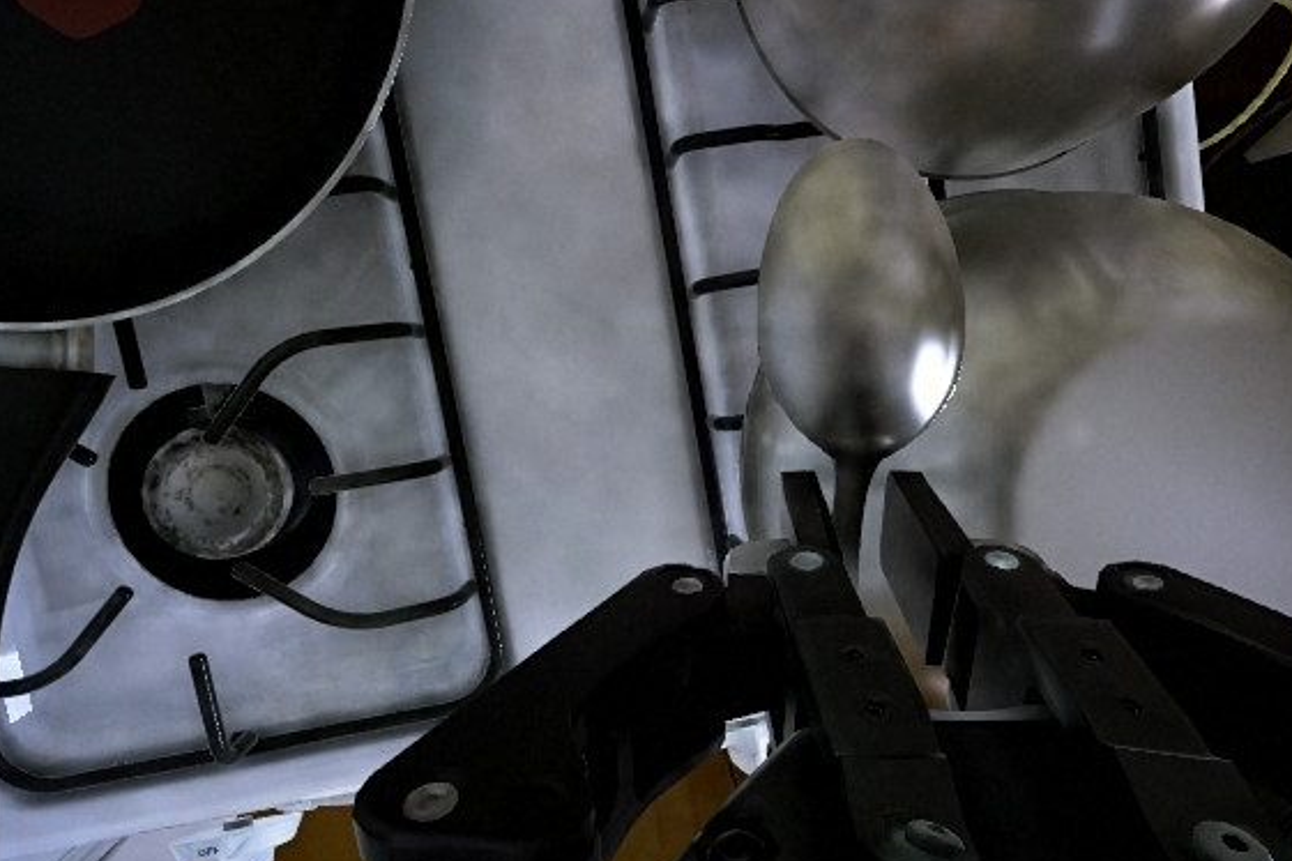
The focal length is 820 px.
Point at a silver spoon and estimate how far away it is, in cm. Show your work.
Pixel: (830, 291)
Edges: (861, 138), (861, 522)
Size in the image = 522 − 138 = 384 px
True size ≈ 7.7 cm
Distance from the camera = focal length × true size ÷ size in the image = 820 × 7.7 ÷ 384 = 16.4 cm
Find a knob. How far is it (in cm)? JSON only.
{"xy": [242, 843], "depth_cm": 40.7}
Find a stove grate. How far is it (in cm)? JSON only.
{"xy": [249, 737], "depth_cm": 35.8}
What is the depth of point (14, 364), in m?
0.281
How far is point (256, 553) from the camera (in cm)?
43.5
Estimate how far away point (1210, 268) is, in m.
0.216
